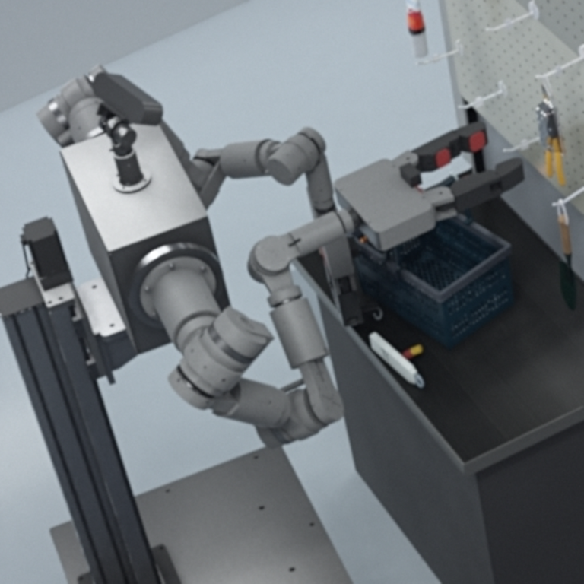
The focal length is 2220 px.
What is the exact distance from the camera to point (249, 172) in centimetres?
426.3

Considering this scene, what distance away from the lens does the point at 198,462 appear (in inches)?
206.99

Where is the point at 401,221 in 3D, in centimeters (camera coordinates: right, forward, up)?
(18.8, 379.2, 12.0)

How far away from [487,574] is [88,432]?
3.004ft

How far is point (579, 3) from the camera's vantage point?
12.672 feet

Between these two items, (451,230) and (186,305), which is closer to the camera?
(186,305)

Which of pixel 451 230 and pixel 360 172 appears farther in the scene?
pixel 451 230

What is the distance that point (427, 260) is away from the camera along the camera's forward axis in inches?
181.70

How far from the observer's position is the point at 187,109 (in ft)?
20.76

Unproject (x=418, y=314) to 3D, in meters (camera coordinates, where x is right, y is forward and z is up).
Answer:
(0.252, 4.426, -0.045)

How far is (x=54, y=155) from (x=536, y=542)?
235.4cm

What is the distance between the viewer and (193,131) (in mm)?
6243

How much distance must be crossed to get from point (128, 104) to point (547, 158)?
2.650ft

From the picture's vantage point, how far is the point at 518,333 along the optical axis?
14.448 feet

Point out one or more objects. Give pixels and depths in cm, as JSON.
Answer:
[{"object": "dark blue crate", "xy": [462, 240], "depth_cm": 449.1}, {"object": "yellow handled pliers", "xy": [550, 143], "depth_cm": 395.6}]

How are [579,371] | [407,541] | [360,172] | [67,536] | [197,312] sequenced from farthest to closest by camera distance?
[407,541] → [67,536] → [579,371] → [360,172] → [197,312]

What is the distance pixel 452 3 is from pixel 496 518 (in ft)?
3.35

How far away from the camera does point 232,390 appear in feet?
12.01
